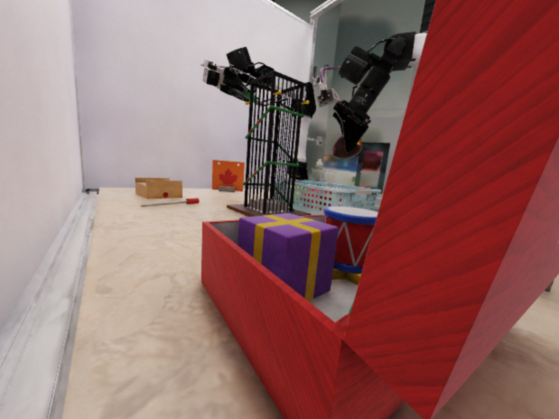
Query: i need the depth for the box at (466, 188)
(A) 23 mm
(B) 108 mm
(C) 50 mm
(D) 11 mm
Result: C
Query: Determine whether the light brown wooden block at (167, 186) is positioned farther from the camera than the black barred tower at (251, 210).
(A) Yes
(B) No
Result: A
Query: Estimate the distance between the camera and the dark fake fruit at (339, 153).
(A) 1021 mm
(B) 404 mm
(C) 642 mm
(D) 1622 mm
Result: C
Query: Okay, point (517, 386) versus the thin square panel at (233, 179): which one's closer to the camera?
(A) point (517, 386)
(B) the thin square panel at (233, 179)
Result: A
Query: Estimate depth: point (60, 195).
(A) 45 mm
(B) 196 mm
(C) 94 mm
(D) 409 mm
Result: D
Query: which of point (312, 247) and point (476, 347) does the camera see from farther away
(A) point (312, 247)
(B) point (476, 347)
Result: A
Query: How far is point (182, 228) from me, looking through this camera?
(A) 236 mm
(B) 408 mm
(C) 136 mm
Result: B
Query: Which one is farther, camera-wise: point (392, 187) or point (204, 398)?
(A) point (204, 398)
(B) point (392, 187)
Result: A
